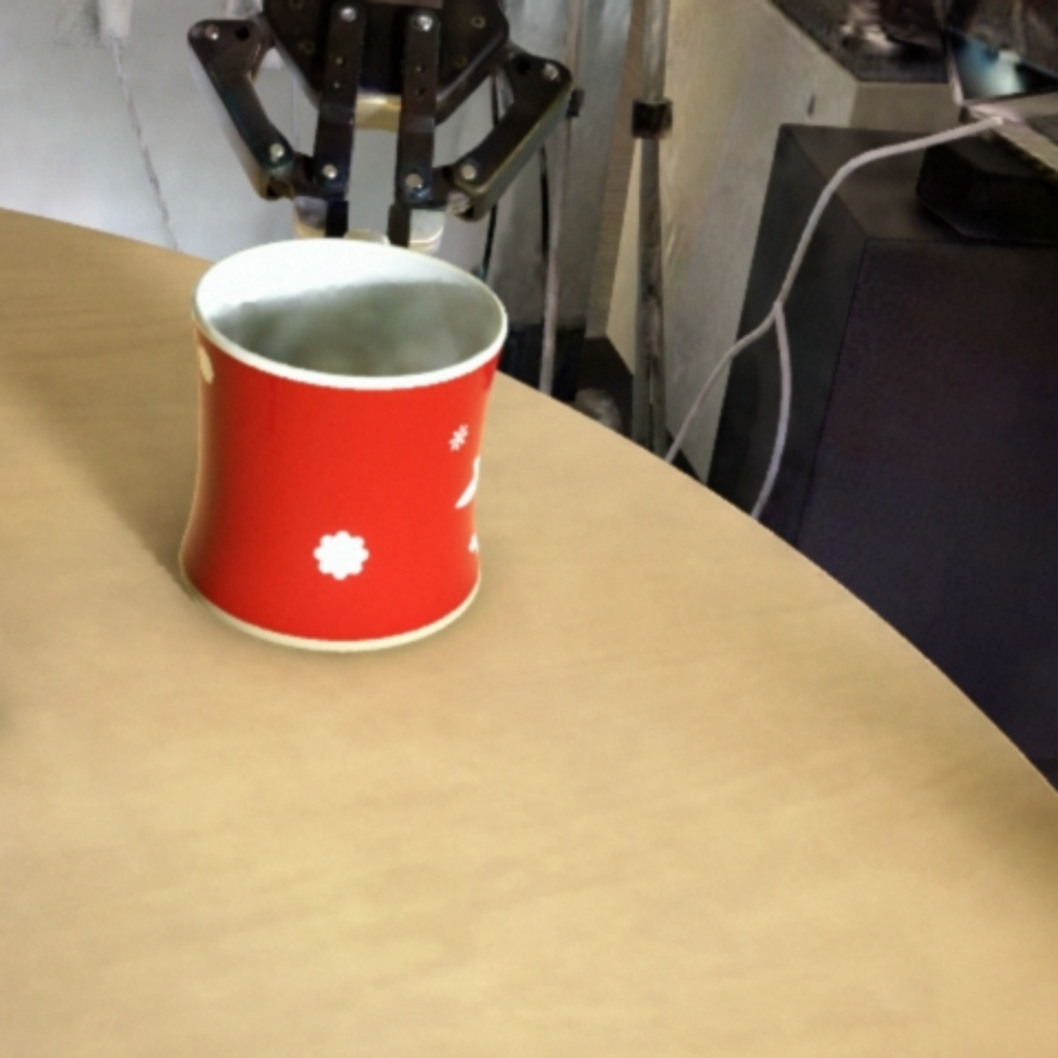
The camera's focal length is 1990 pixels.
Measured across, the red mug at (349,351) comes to 83mm.
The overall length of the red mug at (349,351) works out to 132mm.
